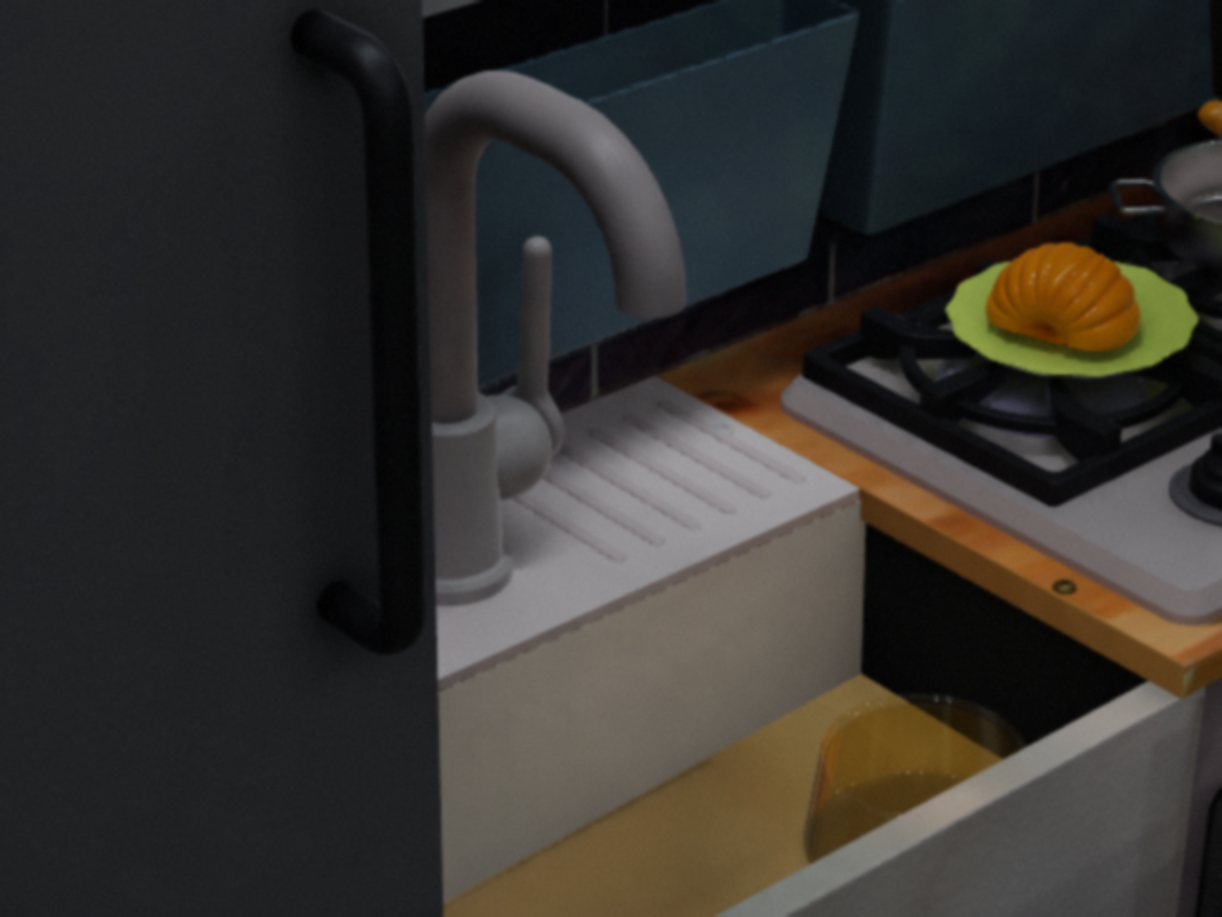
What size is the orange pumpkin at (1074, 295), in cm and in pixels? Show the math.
Physical span ≈ 6.2 cm
Edge pixels: (998, 275), (1141, 313)
Span in pixels = sqrt((1141 - 998)^2 + (313 - 275)^2) = 148 px
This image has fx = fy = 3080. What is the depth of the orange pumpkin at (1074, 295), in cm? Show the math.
Distance = focal length * physical span / span in pixels = 3080 * 6.2 / 148 = 129.0 cm
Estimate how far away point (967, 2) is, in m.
1.319
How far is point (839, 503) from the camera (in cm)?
126.2
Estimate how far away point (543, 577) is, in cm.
120.4
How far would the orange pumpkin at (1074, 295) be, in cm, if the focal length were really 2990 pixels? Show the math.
Distance = focal length * physical span / span in pixels = 2990 * 6.2 / 148 = 125.3 cm
